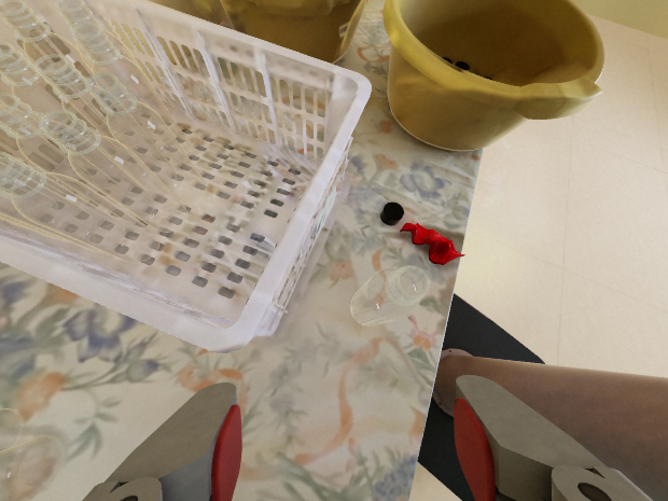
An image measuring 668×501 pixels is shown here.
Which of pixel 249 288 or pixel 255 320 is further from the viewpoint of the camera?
pixel 249 288

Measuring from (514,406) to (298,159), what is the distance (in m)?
0.414

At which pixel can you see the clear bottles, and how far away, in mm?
(71, 213), 215 mm

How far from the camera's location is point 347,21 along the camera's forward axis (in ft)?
1.474

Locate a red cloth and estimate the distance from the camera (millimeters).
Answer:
[441,244], 367 millimeters

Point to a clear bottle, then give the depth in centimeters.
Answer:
[371,308], 23.0 centimeters

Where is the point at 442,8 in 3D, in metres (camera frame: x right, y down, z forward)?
(0.224, -0.503, 0.491)

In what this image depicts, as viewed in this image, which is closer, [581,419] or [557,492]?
[557,492]

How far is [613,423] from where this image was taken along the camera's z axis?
291mm

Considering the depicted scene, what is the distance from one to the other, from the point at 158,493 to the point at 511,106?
0.469m

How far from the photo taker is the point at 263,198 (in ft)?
1.245

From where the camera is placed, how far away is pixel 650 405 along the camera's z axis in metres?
0.271

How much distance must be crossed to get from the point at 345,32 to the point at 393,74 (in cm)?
15.9

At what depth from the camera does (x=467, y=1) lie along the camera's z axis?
486mm

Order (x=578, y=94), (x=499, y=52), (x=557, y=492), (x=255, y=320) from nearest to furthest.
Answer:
(x=557, y=492) < (x=255, y=320) < (x=578, y=94) < (x=499, y=52)

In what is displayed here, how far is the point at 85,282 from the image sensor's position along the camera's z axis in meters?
0.164

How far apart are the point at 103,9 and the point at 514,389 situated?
0.870m

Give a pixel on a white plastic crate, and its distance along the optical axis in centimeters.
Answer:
(148, 304), 16.3 centimeters

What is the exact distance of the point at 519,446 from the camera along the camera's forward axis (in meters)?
0.075

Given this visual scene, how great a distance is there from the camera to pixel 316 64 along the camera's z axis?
0.272 meters

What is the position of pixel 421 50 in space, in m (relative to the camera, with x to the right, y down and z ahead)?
(0.119, -0.273, 0.322)
